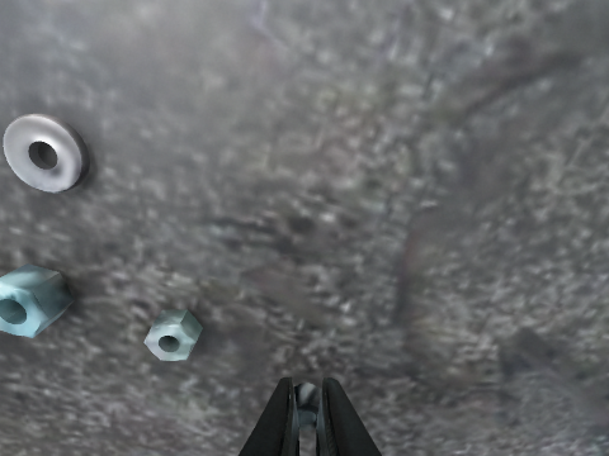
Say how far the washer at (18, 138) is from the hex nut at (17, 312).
4.8cm
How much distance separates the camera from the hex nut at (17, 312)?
8.9cm
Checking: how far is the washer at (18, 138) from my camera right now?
7.6cm
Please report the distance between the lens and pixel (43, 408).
11.2cm
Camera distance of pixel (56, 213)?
8.7cm
